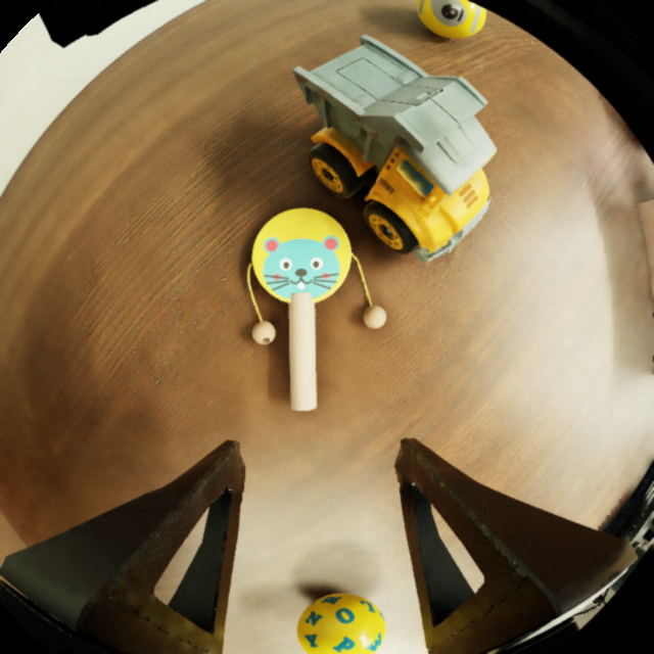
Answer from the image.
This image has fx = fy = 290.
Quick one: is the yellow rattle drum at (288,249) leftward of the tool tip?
Yes

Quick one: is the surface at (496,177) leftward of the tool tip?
No

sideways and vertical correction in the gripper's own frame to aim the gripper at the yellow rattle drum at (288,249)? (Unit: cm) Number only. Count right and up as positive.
(-1.5, 6.0)

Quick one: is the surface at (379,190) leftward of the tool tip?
No

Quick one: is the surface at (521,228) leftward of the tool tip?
No

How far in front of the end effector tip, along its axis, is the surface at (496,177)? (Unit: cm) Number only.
10.8

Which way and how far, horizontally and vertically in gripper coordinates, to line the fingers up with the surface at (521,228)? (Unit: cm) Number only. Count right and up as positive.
(13.6, 8.1)

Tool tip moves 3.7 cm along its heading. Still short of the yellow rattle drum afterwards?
Yes

